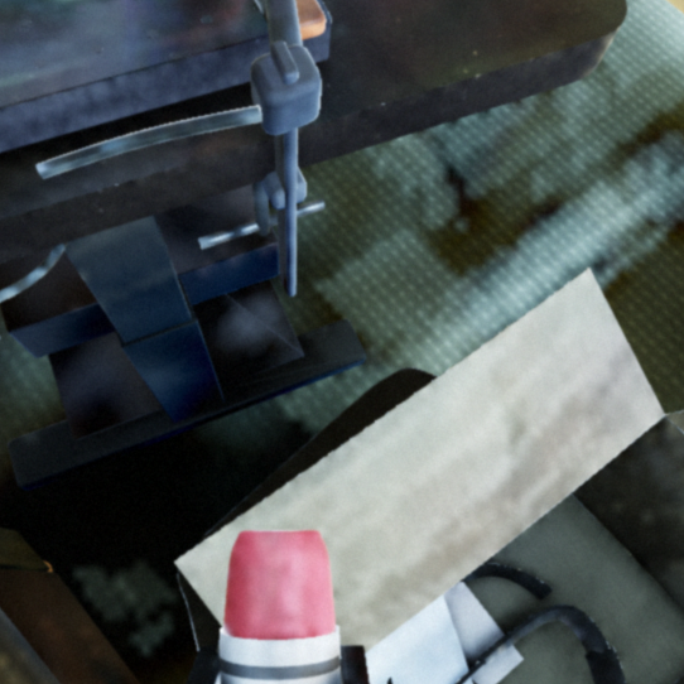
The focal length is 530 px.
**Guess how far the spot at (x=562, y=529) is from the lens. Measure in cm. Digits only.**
47.2

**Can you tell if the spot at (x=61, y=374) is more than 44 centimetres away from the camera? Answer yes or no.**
Yes.

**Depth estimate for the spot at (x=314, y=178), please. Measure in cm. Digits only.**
122.5

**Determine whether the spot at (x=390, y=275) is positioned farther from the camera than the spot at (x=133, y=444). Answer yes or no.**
Yes.

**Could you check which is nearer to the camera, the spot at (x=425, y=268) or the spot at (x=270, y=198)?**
spot at (x=270, y=198)

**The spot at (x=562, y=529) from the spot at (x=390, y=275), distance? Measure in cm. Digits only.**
73.0

